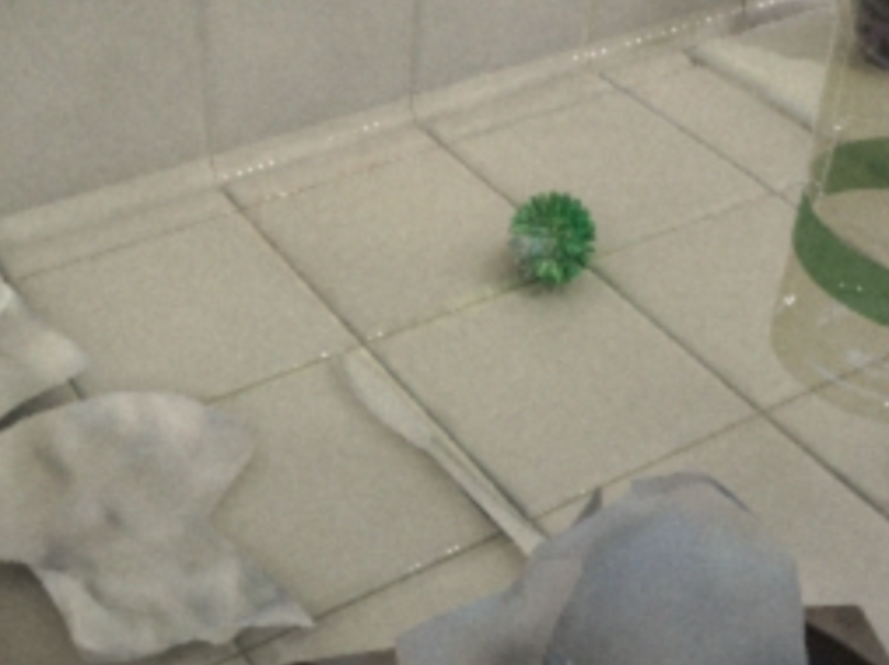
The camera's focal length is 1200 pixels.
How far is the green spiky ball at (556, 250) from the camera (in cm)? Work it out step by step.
True span: about 3.9 cm
Endpoints: (539, 196), (567, 282)
Span in pixels = sqrt((567 - 539)^2 + (282 - 196)^2) = 90 px
Distance from the camera = focal length * true span / span in pixels = 1200 * 3.9 / 90 = 52.0 cm
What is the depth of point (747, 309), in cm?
50.1
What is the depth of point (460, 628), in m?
0.158
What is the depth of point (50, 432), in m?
0.432
